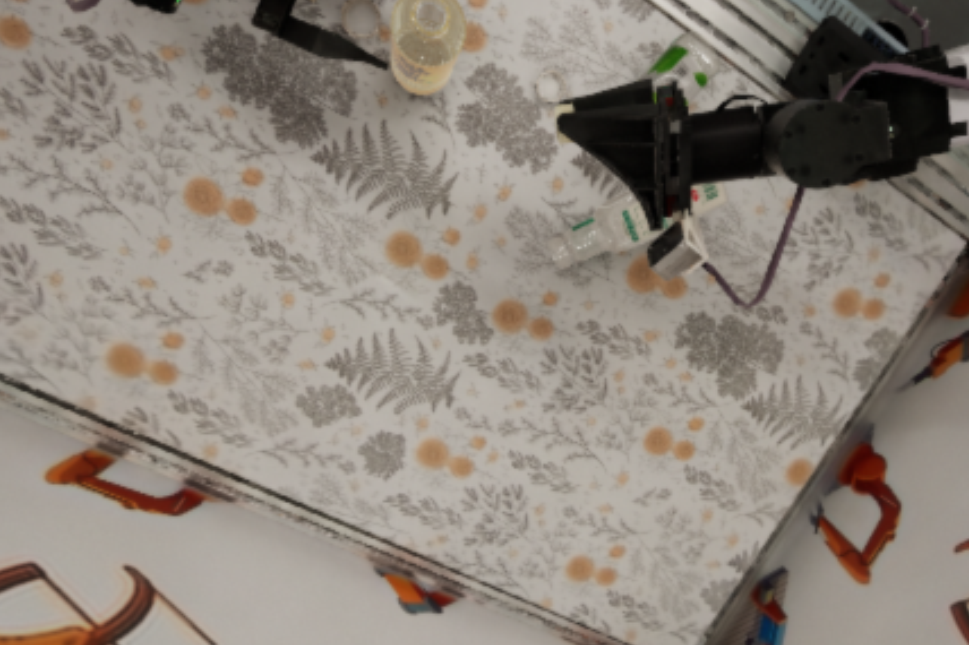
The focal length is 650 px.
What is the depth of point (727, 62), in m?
0.763
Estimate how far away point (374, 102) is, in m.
0.703
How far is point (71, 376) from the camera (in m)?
0.719
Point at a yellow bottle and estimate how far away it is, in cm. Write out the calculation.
Location: (433, 55)
Edge pixels: (391, 39), (466, 39)
Size in pixels = 466 - 391 = 75 px
True size ≈ 6.1 cm
Distance = focal length * true size / size in pixels = 650 * 6.1 / 75 = 52.9 cm
